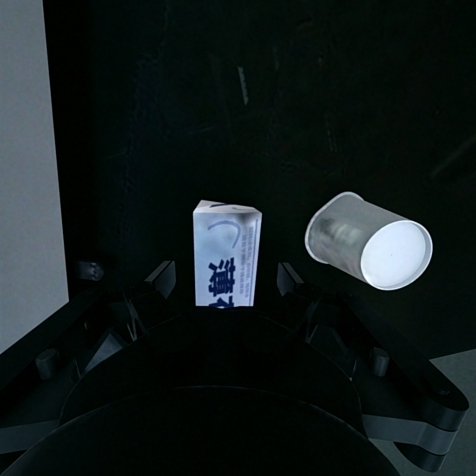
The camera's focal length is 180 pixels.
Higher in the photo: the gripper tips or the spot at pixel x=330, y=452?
In the photo, the gripper tips appear higher than the spot at pixel x=330, y=452.
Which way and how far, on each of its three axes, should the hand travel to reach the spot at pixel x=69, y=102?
Expressed in the hand's own frame, the displacement to the spot at pixel x=69, y=102 is 14.5 cm left, 14.6 cm up and 5.2 cm forward.
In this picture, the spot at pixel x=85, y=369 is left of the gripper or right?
Relative to the end effector, the spot at pixel x=85, y=369 falls on the left.
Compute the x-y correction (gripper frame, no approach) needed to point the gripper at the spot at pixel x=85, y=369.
In gripper coordinates, pointing the fingers straight at the spot at pixel x=85, y=369 calls for a shift of 18.0 cm left and 15.0 cm down.
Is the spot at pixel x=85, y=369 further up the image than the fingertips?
No.
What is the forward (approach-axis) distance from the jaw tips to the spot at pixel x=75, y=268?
The spot at pixel x=75, y=268 lies ahead of the gripper tips, along the gripper axis, by 2.2 cm.
